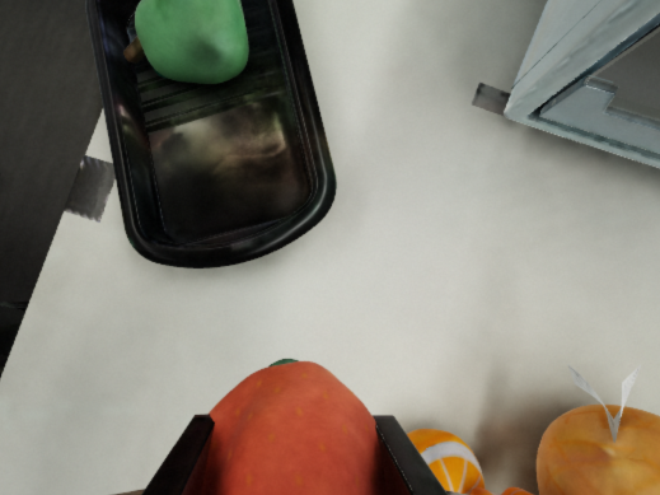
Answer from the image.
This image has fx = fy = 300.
Getting the fingertips onto the green pear plush located at (201, 33) requires moving 6cm left, 21cm up and 11cm forward.
